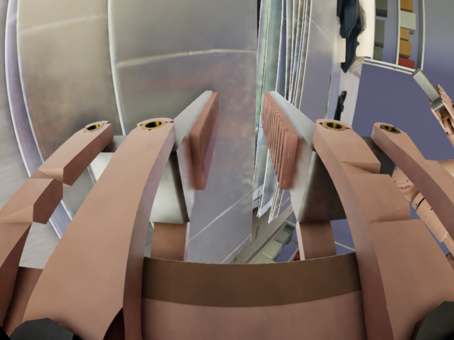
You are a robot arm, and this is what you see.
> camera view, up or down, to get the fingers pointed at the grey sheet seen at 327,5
up
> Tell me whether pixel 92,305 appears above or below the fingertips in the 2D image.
below
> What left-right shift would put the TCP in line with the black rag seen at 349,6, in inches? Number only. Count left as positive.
-7.2
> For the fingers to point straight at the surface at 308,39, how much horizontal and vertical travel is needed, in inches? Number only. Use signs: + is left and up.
[-2.3, 1.8]
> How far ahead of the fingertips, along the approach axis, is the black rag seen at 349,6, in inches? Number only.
8.7
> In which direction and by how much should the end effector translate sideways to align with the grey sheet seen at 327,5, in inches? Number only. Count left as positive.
-3.8
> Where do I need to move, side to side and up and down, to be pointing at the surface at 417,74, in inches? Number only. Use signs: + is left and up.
[-11.7, 1.4]
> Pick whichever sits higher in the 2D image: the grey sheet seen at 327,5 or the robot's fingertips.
the grey sheet seen at 327,5
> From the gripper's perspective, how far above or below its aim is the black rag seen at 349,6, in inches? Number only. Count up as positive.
5.0
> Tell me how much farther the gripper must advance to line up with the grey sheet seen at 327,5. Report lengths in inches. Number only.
4.6
